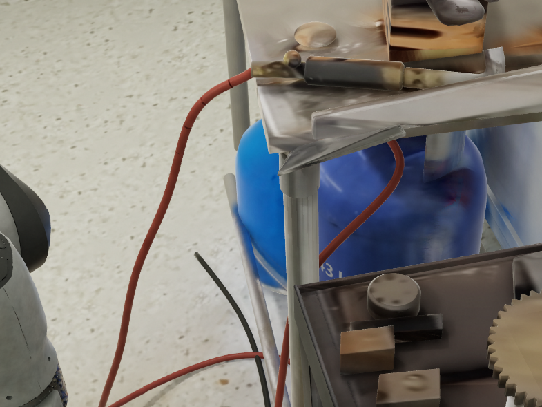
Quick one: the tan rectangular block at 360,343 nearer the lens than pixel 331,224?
Yes
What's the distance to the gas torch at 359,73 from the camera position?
1.36 m
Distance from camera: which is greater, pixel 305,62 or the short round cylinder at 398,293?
Pixel 305,62
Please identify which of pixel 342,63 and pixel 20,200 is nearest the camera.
Pixel 20,200
